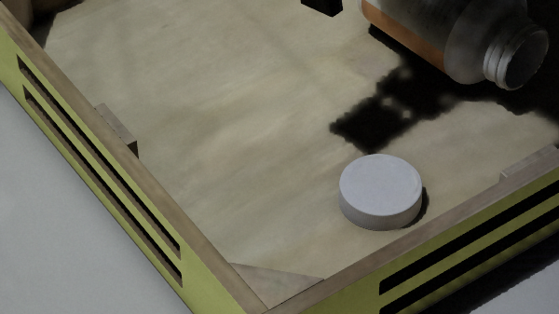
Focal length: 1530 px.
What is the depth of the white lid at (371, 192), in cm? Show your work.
True size ≈ 3.9 cm
Edge pixels: (338, 192), (422, 192)
Size in pixels = 422 − 338 = 84 px
Distance = focal length × true size ÷ size in pixels = 1530 × 3.9 ÷ 84 = 71.0 cm
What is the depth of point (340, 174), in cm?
74.0
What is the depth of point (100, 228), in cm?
71.8
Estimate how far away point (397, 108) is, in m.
0.770
